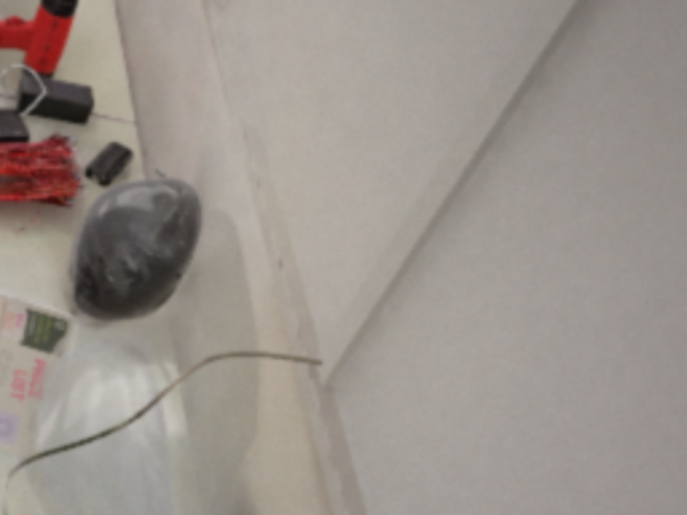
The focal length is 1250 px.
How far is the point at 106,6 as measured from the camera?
8.368 feet

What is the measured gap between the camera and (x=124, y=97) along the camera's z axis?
2.36 metres

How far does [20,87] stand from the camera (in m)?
2.19

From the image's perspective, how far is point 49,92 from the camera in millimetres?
2193
